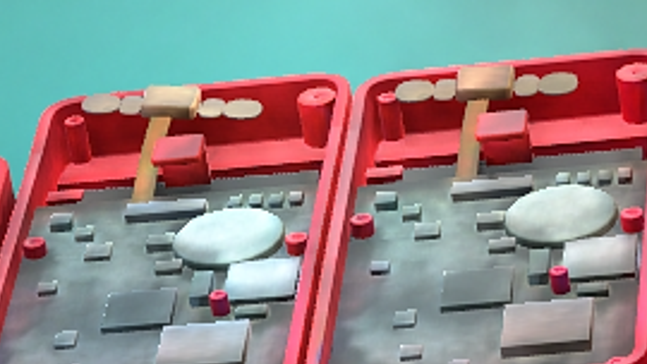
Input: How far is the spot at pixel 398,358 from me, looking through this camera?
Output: 104.4 centimetres.
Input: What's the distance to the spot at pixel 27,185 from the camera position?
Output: 111.5 centimetres.
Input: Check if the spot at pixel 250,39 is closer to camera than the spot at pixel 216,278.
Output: No.
